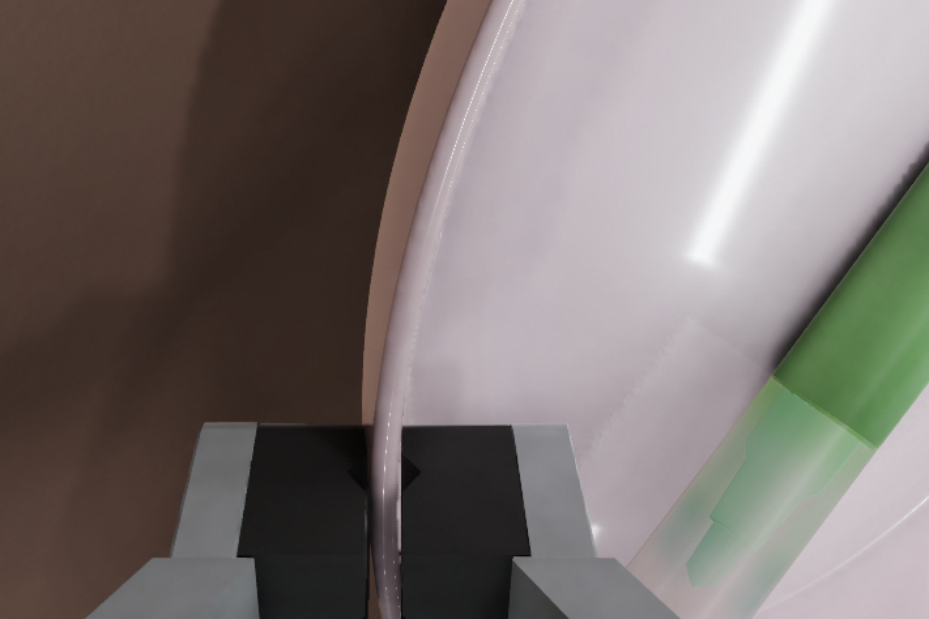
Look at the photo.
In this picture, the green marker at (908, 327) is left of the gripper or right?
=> Right
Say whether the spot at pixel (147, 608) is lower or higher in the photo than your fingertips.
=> Lower
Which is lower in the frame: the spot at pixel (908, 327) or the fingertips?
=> The fingertips
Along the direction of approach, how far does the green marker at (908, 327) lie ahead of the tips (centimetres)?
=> About 3.2 centimetres
